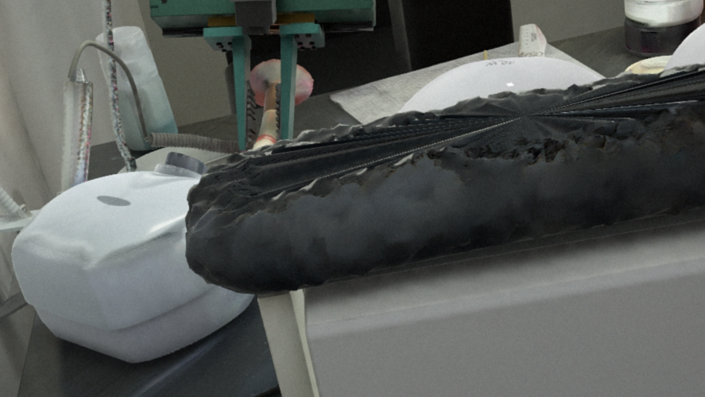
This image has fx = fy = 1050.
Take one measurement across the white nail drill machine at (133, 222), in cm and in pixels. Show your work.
Physical size ≈ 13.6 cm
Edges: (50, 330), (186, 155)
Size in pixels = √((186 - 50)² + (330 - 155)²) = 222 px
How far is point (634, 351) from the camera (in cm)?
43.0
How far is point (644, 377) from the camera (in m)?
0.437
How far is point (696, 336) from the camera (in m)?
0.427
